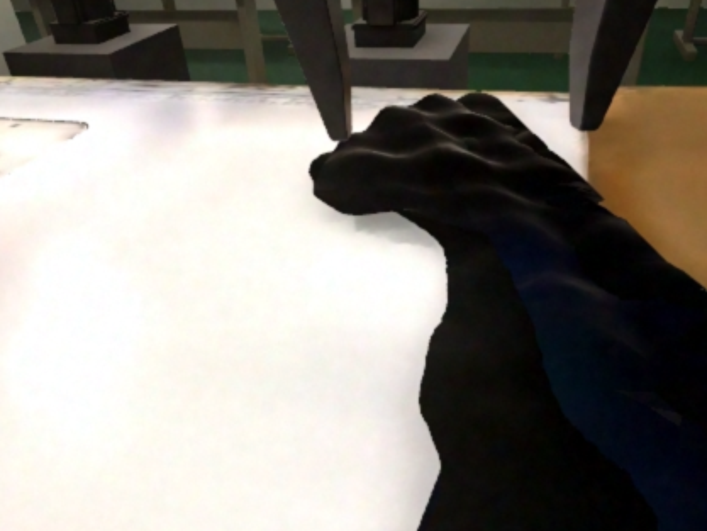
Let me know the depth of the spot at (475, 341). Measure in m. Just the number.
0.195
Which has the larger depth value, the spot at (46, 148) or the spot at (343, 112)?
spot at (46, 148)
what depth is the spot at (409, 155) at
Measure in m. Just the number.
0.310
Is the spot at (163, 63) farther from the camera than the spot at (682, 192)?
Yes.
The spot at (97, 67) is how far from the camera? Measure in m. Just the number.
0.636
